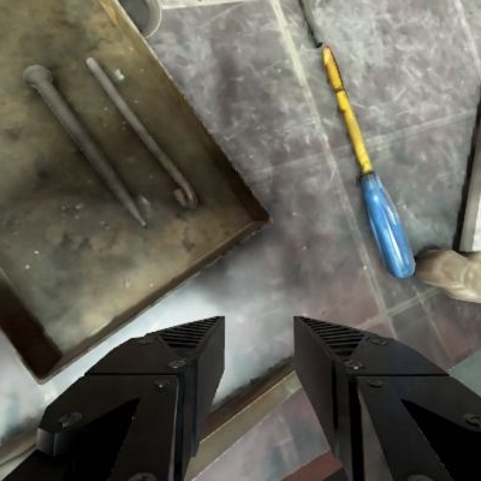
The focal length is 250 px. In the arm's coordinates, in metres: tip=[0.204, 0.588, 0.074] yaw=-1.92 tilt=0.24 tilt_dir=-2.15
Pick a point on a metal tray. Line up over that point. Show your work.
Metal tray: pixel (10, 245)
Where the gripper would land: (237, 315)
Error right in the picture: about -0.147 m
Error up in the picture: about 0.052 m
Picture right, in the arm's axes = (cos(yaw), sin(yaw)) = (cos(-1.92), sin(-1.92)) = (-0.342, -0.940)
Picture up, in the arm's axes = (-sin(yaw), cos(yaw)) = (0.940, -0.342)
Move = error right * picture right + error up * picture up = -0.147 * (-0.342, -0.940) + 0.052 * (0.940, -0.342) = (0.099, 0.120) m
Goal = tip + move = (0.204, 0.588) + (0.099, 0.120) = (0.303, 0.708) m
Distance to move = sqrt(0.099^2 + 0.120^2) = 0.156 m
Lined up before the move (within 0.02 m)? 0.156 >= 0.02, so no
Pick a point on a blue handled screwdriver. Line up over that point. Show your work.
Blue handled screwdriver: pixel (385, 212)
Where the gripper would land: (237, 315)
Error right in the picture: about 0.121 m
Error up in the picture: about 0.081 m
Picture right, in the arm's axes = (cos(yaw), sin(yaw)) = (cos(-1.92), sin(-1.92)) = (-0.342, -0.940)
Picture up, in the arm's axes = (-sin(yaw), cos(yaw)) = (0.940, -0.342)
Move = error right * picture right + error up * picture up = 0.121 * (-0.342, -0.940) + 0.081 * (0.940, -0.342) = (0.035, -0.141) m
Goal = tip + move = (0.204, 0.588) + (0.035, -0.141) = (0.239, 0.447) m
Distance to move = sqrt(0.035^2 + (-0.141)^2) = 0.145 m
Lined up before the move (within 0.02 m)? 0.145 >= 0.02, so no
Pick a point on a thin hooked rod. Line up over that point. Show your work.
Thin hooked rod: pixel (125, 111)
Where the gripper would land: (237, 315)
Error right in the picture: about -0.081 m
Error up in the picture: about 0.146 m
Picture right, in the arm's axes = (cos(yaw), sin(yaw)) = (cos(-1.92), sin(-1.92)) = (-0.342, -0.940)
Picture up, in the arm's axes = (-sin(yaw), cos(yaw)) = (0.940, -0.342)
Move = error right * picture right + error up * picture up = -0.081 * (-0.342, -0.940) + 0.146 * (0.940, -0.342) = (0.165, 0.026) m
Goal = tip + move = (0.204, 0.588) + (0.165, 0.026) = (0.369, 0.614) m
Distance to move = sqrt(0.165^2 + 0.026^2) = 0.167 m
Lined up before the move (within 0.02 m)? 0.167 >= 0.02, so no
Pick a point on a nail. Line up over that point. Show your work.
Nail: pixel (36, 75)
Where the gripper would land: (237, 315)
Error right in the picture: about -0.132 m
Error up in the picture: about 0.160 m
Picture right, in the arm's axes = (cos(yaw), sin(yaw)) = (cos(-1.92), sin(-1.92)) = (-0.342, -0.940)
Picture up, in the arm's axes = (-sin(yaw), cos(yaw)) = (0.940, -0.342)
Move = error right * picture right + error up * picture up = -0.132 * (-0.342, -0.940) + 0.160 * (0.940, -0.342) = (0.196, 0.069) m
Goal = tip + move = (0.204, 0.588) + (0.196, 0.069) = (0.400, 0.657) m
Distance to move = sqrt(0.196^2 + 0.069^2) = 0.208 m
Lined up before the move (within 0.02 m)? 0.208 >= 0.02, so no
